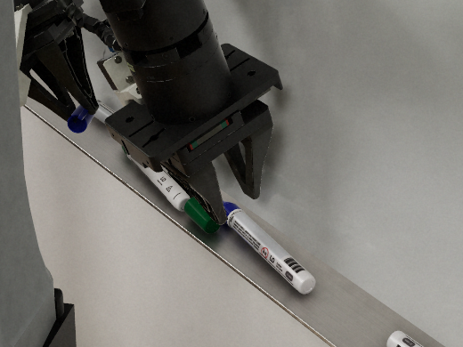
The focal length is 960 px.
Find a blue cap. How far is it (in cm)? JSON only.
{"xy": [85, 119], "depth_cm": 78.1}
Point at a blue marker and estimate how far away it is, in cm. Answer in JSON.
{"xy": [267, 247], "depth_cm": 67.9}
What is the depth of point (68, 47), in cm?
79.9
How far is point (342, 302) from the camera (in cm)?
64.8
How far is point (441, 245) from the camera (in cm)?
58.5
